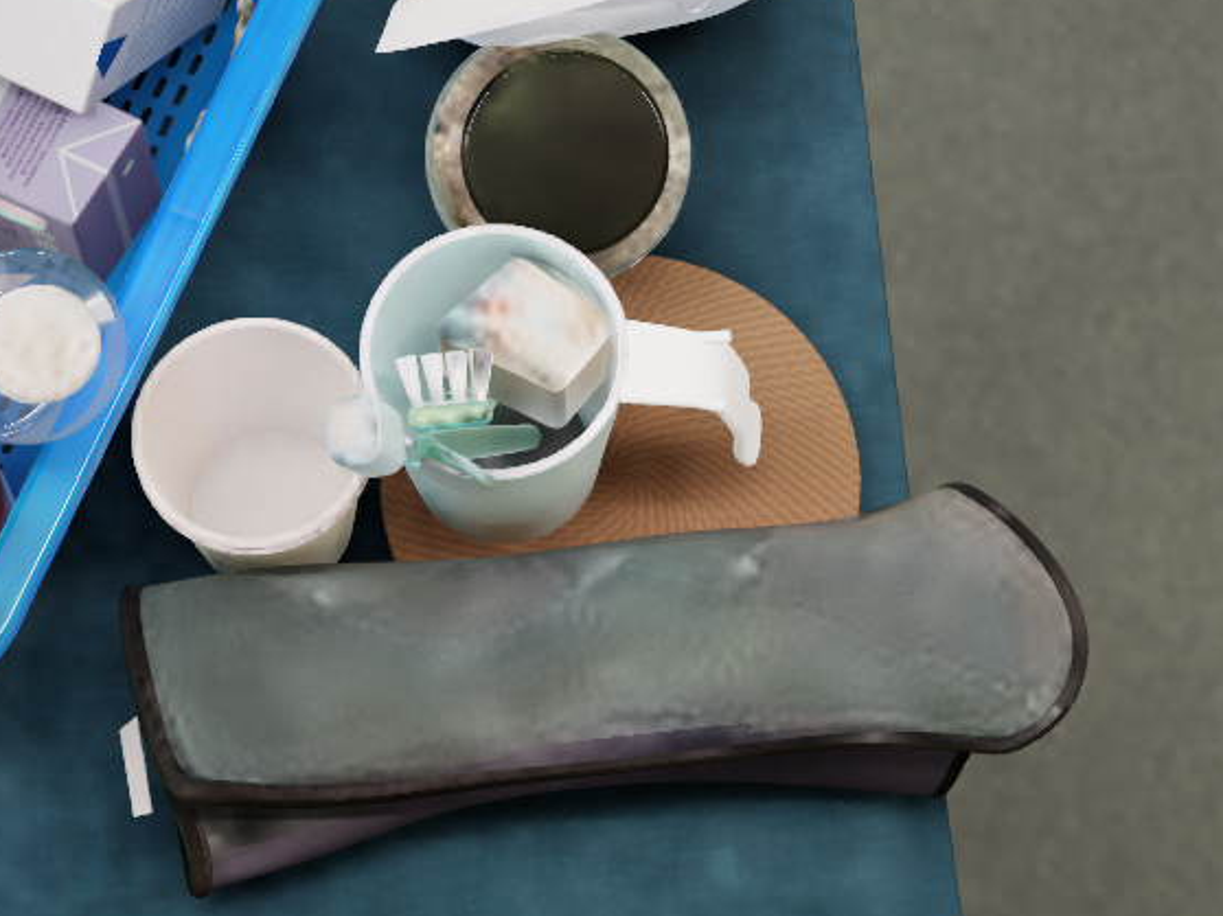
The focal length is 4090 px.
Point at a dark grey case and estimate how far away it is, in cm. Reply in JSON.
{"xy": [465, 649], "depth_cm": 123.4}
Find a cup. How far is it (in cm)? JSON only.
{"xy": [270, 391], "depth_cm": 128.6}
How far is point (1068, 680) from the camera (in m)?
1.213
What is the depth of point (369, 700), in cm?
122.7
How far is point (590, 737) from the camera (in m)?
1.227
